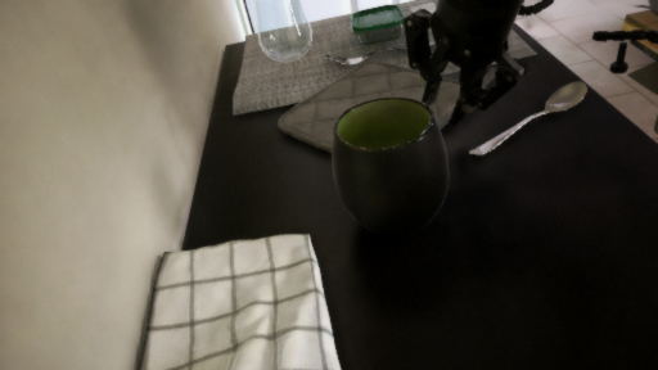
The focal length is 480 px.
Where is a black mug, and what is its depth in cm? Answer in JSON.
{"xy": [408, 165], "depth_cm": 38.8}
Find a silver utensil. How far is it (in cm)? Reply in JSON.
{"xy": [573, 93], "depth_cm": 57.7}
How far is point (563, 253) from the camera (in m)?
0.407
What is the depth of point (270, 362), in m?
0.349
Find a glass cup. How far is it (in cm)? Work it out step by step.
Position in the image: (294, 40)
Edge pixels: (258, 30), (312, 30)
Span in pixels = 312 - 258 = 54 px
Real span ≈ 8.7 cm
Distance from the camera = focal length · real span / span in pixels = 480 · 8.7 / 54 = 77.3 cm
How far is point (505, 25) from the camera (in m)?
0.435
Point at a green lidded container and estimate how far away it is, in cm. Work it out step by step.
Position in the image: (368, 37)
Edge pixels: (360, 37), (400, 32)
Span in pixels = √((400 - 360)² + (37 - 32)²) = 40 px
Real span ≈ 6.8 cm
Distance from the camera = focal length · real span / span in pixels = 480 · 6.8 / 40 = 81.6 cm
